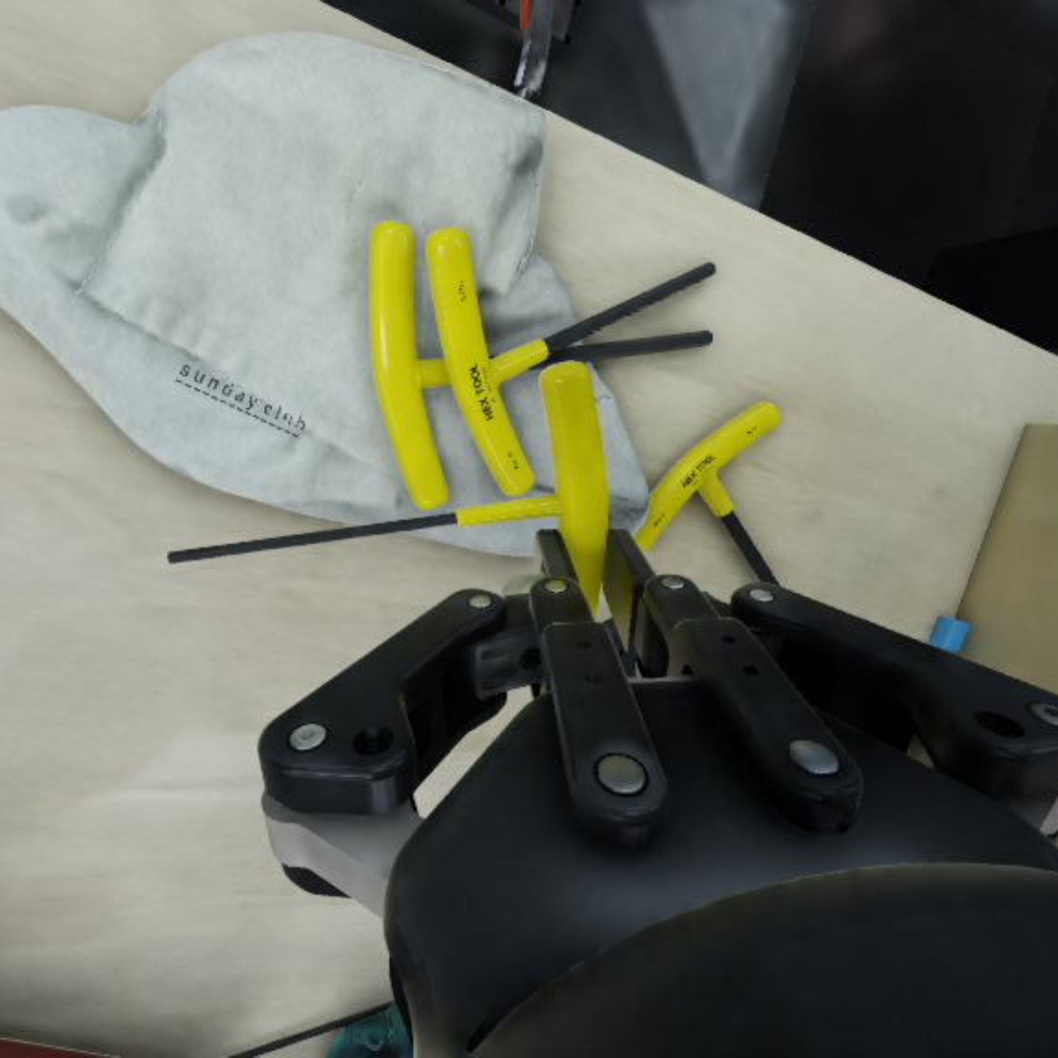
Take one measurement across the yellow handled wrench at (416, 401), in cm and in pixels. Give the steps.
True size ~ 12.8 cm
Edges: (372, 226), (442, 505)
Apparent size = sqrt((442 - 372)**2 + (505 - 226)**2) = 288 px
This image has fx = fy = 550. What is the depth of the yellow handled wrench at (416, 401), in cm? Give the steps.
Distance from the camera = focal length * true size / apparent size = 550 * 12.8 / 288 = 24.4 cm
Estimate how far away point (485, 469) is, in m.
0.292
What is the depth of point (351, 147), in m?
0.223
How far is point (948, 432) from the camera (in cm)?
42.0
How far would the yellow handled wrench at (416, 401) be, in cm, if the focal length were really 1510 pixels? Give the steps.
Distance from the camera = focal length * true size / apparent size = 1510 * 12.8 / 288 = 67.1 cm
